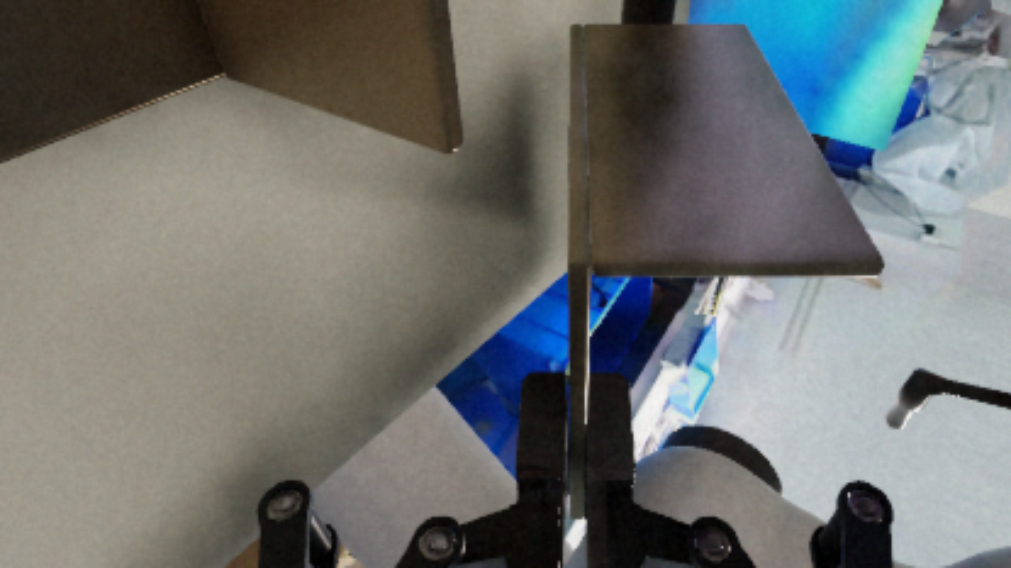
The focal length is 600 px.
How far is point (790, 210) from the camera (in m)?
0.083
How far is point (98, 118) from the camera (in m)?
0.066
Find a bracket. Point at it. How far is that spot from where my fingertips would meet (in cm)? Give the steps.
Where the fingertips would meet: at (575, 394), depth ≈ 11.3 cm
Bracket: at (710, 159), depth ≈ 9.3 cm
Forward = object depth - fingertip depth = 9.3 - 11.3 = -2.0 cm
Right of the fingertips ≈ 2.1 cm
Down from the fingertips ≈ -4.1 cm
Distance = √(forward² + right² + down²) = √((-2.0)² + 2.1² + (-4.1)²) = 5.0 cm
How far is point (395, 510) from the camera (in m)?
0.579
